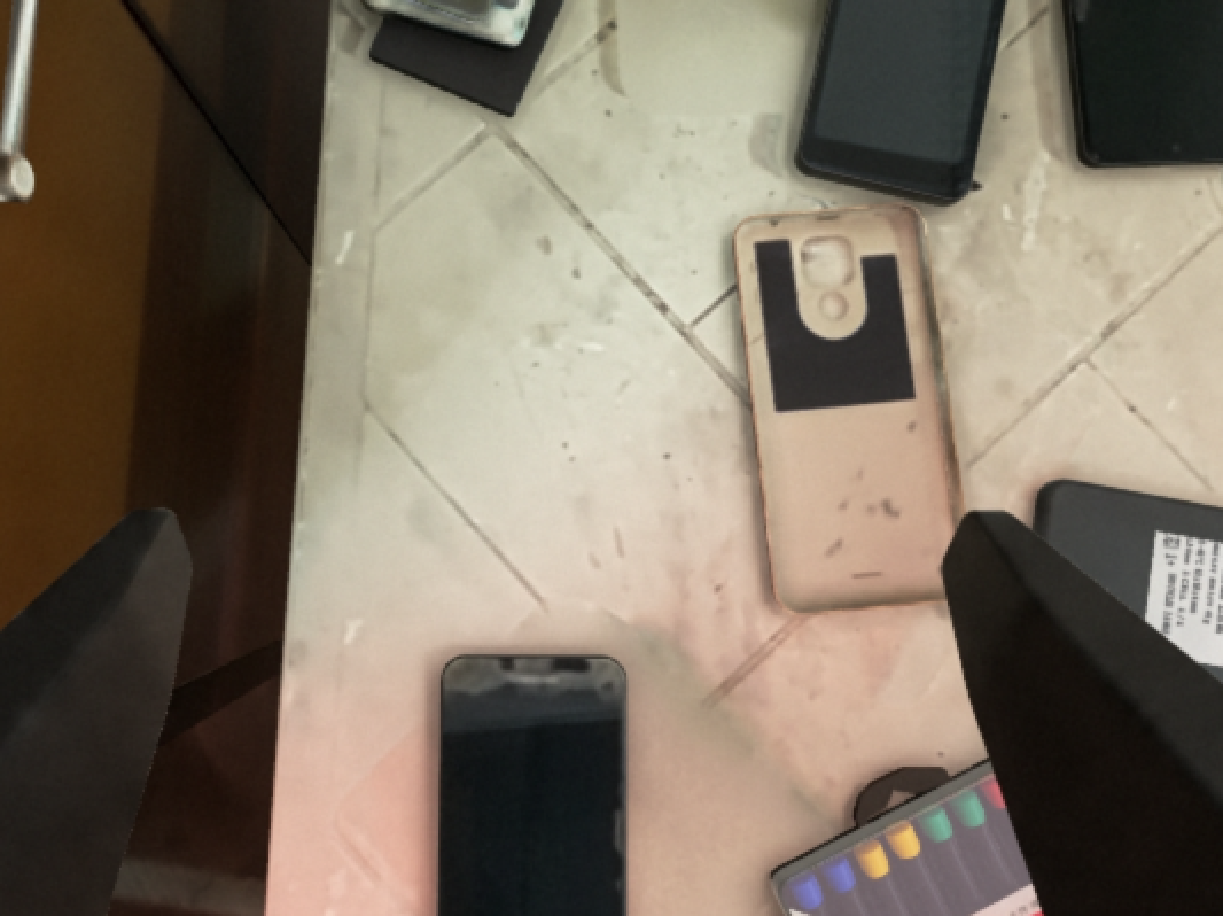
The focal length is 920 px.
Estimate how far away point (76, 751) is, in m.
0.082
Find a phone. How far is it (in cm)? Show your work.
Position in the image: (554, 724)
Endpoints: (438, 786), (626, 786)
Apparent span = 626 - 438 = 188 px
Physical span: about 7.1 cm
Distance from the camera = focal length * physical span / apparent span = 920 * 7.1 / 188 = 34.7 cm
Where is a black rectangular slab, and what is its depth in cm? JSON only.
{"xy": [487, 83], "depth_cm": 37.6}
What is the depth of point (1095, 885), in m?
0.082
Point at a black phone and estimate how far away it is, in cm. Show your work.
Position in the image: (921, 95)
Endpoints: (810, 72), (986, 106)
Apparent span = sqrt((986 - 810)^2 + (106 - 72)^2) = 179 px
Physical span: about 7.3 cm
Distance from the camera = focal length * physical span / apparent span = 920 * 7.3 / 179 = 37.5 cm
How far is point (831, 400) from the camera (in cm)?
37.1
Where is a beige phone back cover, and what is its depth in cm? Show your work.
Position in the image: (822, 453)
Endpoints: (828, 209), (874, 608)
Apparent span = sqrt((874 - 828)^2 + (608 - 209)^2) = 402 px
Physical span: about 16.3 cm
Distance from the camera = focal length * physical span / apparent span = 920 * 16.3 / 402 = 37.3 cm
